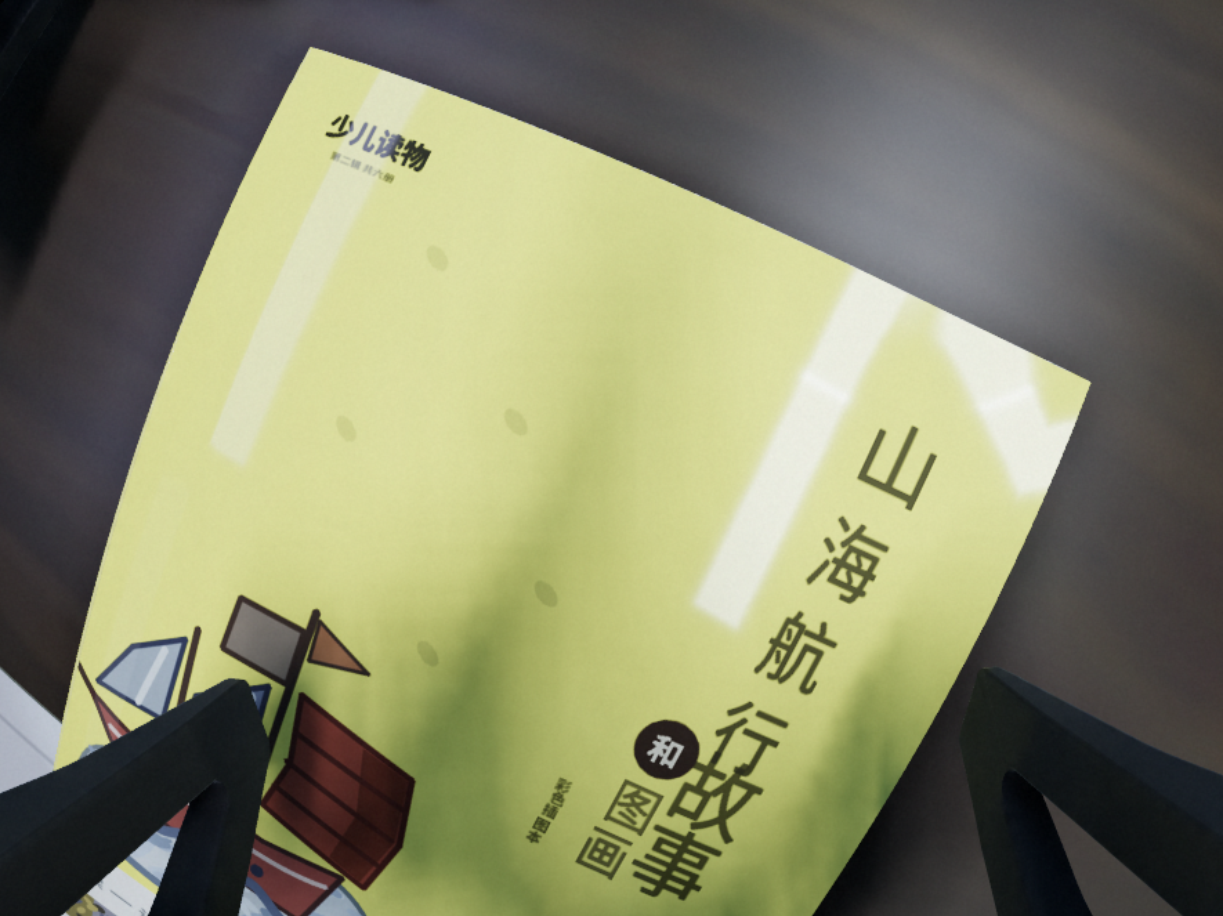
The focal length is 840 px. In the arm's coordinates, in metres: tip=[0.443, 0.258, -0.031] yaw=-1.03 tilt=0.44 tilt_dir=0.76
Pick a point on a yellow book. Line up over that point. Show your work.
Yellow book: pixel (673, 549)
Where the gripper would land: (636, 647)
Offset right in the image ≈ 0.006 m
Offset up in the image ≈ 0.018 m
Image right, in the arm's axes = (cos(yaw), sin(yaw)) = (cos(-1.03), sin(-1.03)) = (0.515, -0.857)
Image up, in the arm's axes = (-sin(yaw), cos(yaw)) = (0.857, 0.515)
Move = offset right × image right + offset up × image up = 0.006 × (0.515, -0.857) + 0.018 × (0.857, 0.515) = (0.019, 0.004) m
Goal = tip + move = (0.443, 0.258) + (0.019, 0.004) = (0.462, 0.262) m
Distance to move = √(0.019² + 0.004²) = 0.019 m
Lined up already (within 0.02 m)? 0.019 < 0.02, so yes
